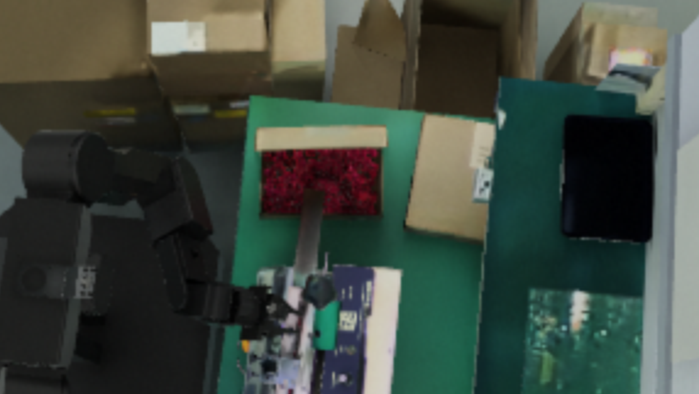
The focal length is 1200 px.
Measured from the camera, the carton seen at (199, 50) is 255 cm away.
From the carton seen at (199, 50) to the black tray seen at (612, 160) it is 89 cm.
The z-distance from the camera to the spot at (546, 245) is 229 cm.
